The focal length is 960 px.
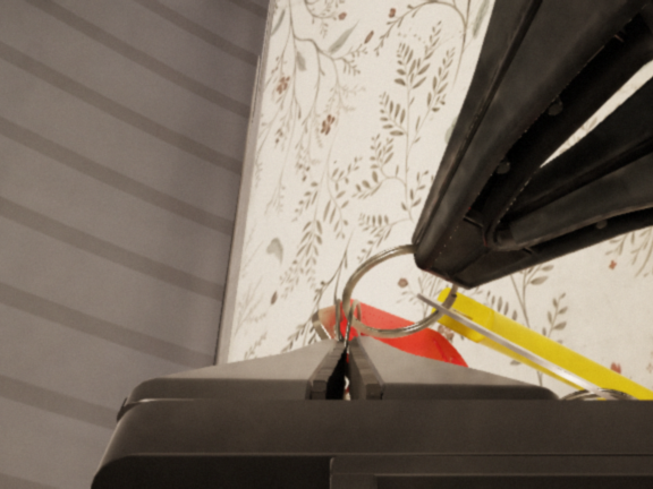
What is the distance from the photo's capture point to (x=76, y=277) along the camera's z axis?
0.64m

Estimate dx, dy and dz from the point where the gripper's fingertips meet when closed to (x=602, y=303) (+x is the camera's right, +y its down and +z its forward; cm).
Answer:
(11.3, 0.1, 22.4)

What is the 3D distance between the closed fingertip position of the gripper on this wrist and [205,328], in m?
0.51

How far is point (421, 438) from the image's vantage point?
0.09 metres

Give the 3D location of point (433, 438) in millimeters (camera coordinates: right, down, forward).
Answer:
(10, 19, 92)

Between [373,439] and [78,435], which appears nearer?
[373,439]

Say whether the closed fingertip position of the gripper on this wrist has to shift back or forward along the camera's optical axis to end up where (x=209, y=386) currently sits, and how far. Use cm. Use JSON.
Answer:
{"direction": "back", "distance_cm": 7.4}

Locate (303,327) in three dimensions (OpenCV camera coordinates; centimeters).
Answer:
(-1.4, 5.0, 57.7)

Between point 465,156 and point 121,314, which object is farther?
point 121,314

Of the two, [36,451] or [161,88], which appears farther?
[161,88]

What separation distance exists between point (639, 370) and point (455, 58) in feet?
0.82

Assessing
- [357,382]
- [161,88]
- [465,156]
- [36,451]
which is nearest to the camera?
[357,382]

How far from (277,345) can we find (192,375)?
485mm

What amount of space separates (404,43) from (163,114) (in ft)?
0.70

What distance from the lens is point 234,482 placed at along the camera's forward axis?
9.1cm

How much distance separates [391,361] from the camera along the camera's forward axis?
0.423ft

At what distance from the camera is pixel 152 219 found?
0.69 metres

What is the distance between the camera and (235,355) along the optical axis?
24.68 inches

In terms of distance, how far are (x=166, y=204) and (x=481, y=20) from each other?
274 mm

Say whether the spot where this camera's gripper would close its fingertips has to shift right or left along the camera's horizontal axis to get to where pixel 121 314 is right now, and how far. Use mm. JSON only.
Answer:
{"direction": "left", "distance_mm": 140}

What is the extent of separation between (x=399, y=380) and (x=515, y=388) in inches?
0.50

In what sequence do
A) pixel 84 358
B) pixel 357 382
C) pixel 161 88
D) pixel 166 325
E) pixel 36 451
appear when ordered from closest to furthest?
pixel 357 382
pixel 36 451
pixel 84 358
pixel 166 325
pixel 161 88

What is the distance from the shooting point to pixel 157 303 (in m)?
0.67

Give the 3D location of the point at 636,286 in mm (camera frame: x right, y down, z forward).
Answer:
(128, 18, 392)

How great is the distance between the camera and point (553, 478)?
8.6cm

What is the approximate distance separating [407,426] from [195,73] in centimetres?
70.3

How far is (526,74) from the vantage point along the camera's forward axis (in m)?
0.14
